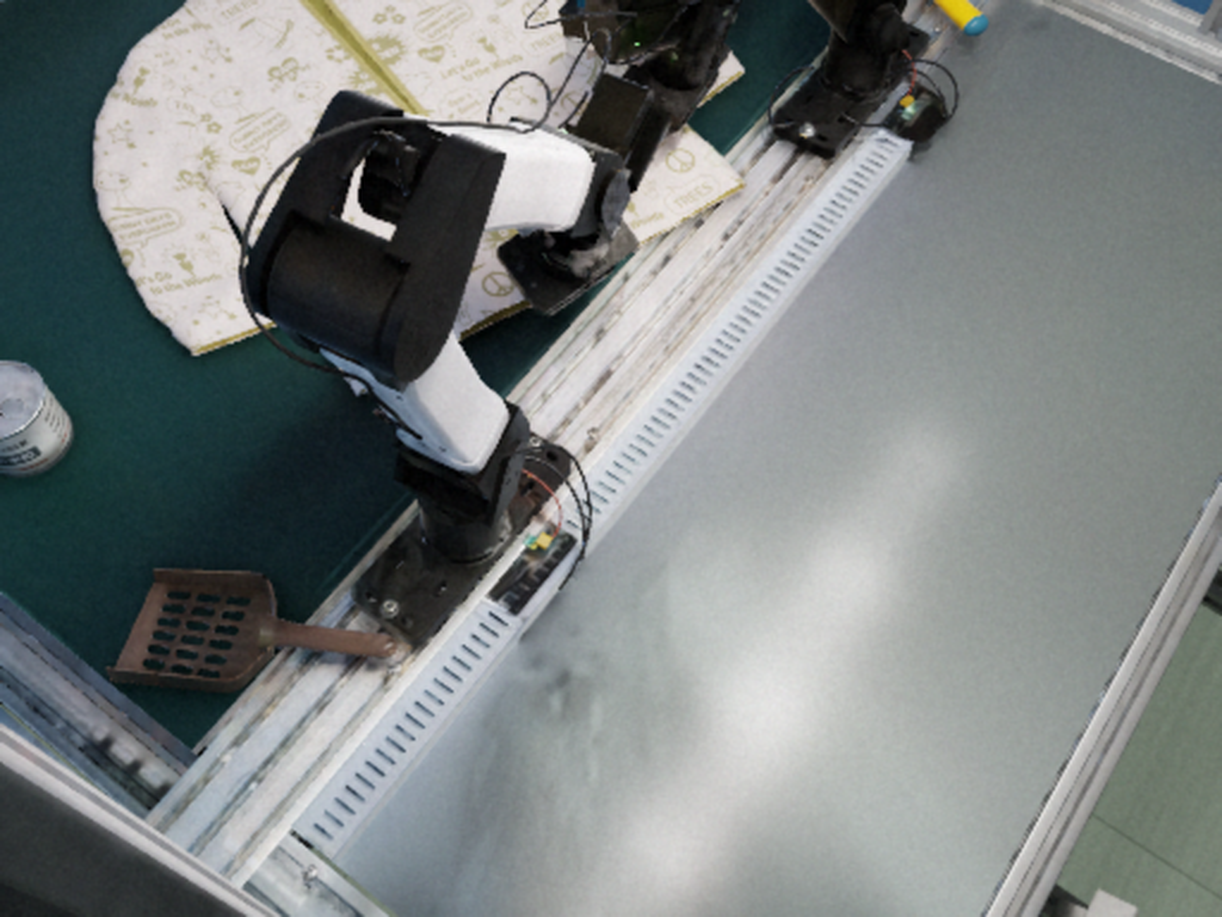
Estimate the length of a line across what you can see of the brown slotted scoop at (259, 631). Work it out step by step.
Actual size ~ 20.3 cm
Edges: (131, 628), (391, 636)
Size in the image = sqrt((391 - 131)**2 + (636 - 628)**2) = 260 px
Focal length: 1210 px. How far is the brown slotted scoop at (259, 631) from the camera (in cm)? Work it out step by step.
Distance = focal length * actual size / size in the image = 1210 * 20.3 / 260 = 94.5 cm
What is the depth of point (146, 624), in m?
0.927
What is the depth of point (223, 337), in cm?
104.3
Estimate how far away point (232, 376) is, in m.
1.041
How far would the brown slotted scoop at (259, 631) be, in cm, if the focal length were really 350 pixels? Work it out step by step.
Distance = focal length * actual size / size in the image = 350 * 20.3 / 260 = 27.3 cm
